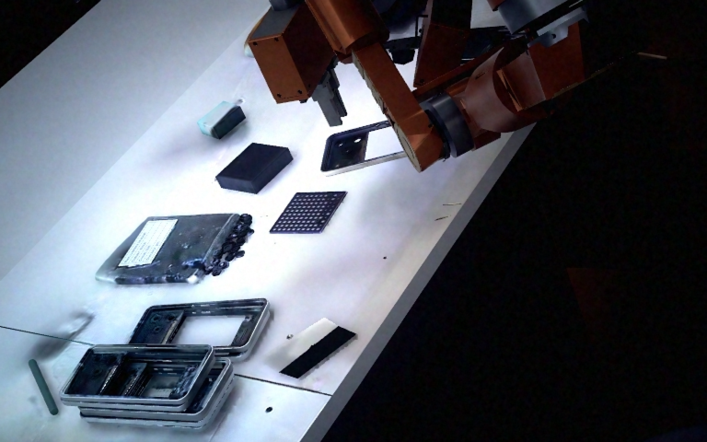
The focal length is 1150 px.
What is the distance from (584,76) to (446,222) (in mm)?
620

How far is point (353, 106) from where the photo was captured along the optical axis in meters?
1.644

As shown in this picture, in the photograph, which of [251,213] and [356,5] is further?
[251,213]

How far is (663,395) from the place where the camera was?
193.2cm

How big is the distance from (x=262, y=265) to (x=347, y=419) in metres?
0.923

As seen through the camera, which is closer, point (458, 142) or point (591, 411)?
point (458, 142)

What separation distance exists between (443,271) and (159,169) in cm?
96.4

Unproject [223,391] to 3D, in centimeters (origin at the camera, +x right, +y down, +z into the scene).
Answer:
(-13.8, 18.1, 122.4)

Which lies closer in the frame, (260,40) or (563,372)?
(260,40)

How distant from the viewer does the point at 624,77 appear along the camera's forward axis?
1.545 meters

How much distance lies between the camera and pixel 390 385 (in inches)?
90.30

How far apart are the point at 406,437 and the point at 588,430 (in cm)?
34.8

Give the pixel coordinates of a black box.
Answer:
(247, 165)

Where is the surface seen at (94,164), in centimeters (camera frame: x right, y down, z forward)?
(-40.6, -8.9, 180.5)

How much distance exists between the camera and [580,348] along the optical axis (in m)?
2.181

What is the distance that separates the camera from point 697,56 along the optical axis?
58.20 inches

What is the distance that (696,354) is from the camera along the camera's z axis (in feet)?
6.016

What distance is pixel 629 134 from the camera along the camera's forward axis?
5.264 ft
